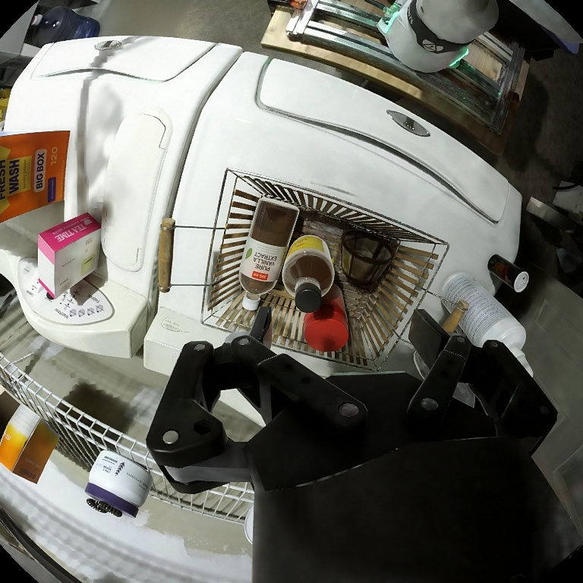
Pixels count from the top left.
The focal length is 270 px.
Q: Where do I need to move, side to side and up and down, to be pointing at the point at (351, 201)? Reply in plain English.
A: In the plane perpendicular to the gripper's axis, the tool must move to align with the point at (351, 201) by 5.7 cm right and 6.3 cm up.
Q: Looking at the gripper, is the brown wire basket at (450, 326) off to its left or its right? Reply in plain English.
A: The brown wire basket at (450, 326) is positioned to the gripper's right.
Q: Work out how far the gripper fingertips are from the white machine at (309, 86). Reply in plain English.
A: The gap between the jaw tips and the white machine at (309, 86) is about 42.2 cm.
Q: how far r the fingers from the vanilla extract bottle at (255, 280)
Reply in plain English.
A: From the end effector fingertips to the vanilla extract bottle at (255, 280) it is 25.8 cm.
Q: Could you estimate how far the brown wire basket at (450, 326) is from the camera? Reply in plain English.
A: Measured from the camera, the brown wire basket at (450, 326) is 35.7 cm away.
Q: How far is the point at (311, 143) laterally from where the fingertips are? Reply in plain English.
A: Compared with the fingertips, the point at (311, 143) sits off to the side by 1.0 cm left.
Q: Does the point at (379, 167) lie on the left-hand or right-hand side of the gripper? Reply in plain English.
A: Compared with the jaws, the point at (379, 167) is off to the right.
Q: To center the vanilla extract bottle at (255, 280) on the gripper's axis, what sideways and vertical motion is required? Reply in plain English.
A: To line the gripper up with the vanilla extract bottle at (255, 280) in its own frame, it should move 9.6 cm left and 5.7 cm down.
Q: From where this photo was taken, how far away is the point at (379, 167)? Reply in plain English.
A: Seen from the camera, the point at (379, 167) lies at a depth of 38.4 cm.
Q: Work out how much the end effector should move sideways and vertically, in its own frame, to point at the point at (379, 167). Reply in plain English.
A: The in-plane displacement from the gripper axis to the point at (379, 167) amounts to 10.0 cm right and 12.4 cm up.
